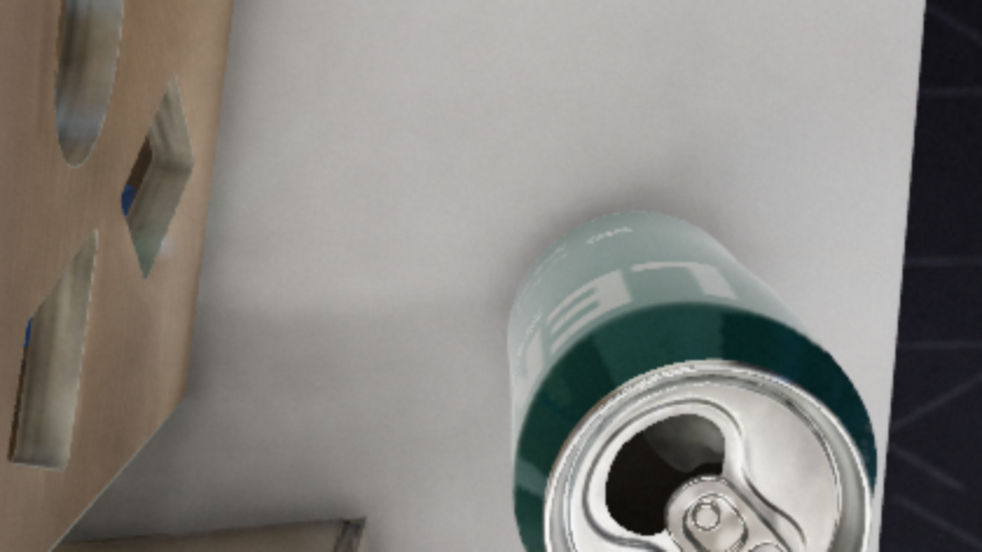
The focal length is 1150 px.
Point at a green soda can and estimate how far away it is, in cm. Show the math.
Pixel: (669, 424)
Opposite edges: (512, 447), (874, 435)
Apparent size = √((874 - 512)² + (447 - 435)²) = 362 px
Actual size ≈ 6.2 cm
Depth = focal length × actual size / apparent size = 1150 × 6.2 / 362 = 19.7 cm
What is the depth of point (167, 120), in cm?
26.2
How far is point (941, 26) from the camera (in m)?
1.044
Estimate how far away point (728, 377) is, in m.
0.189
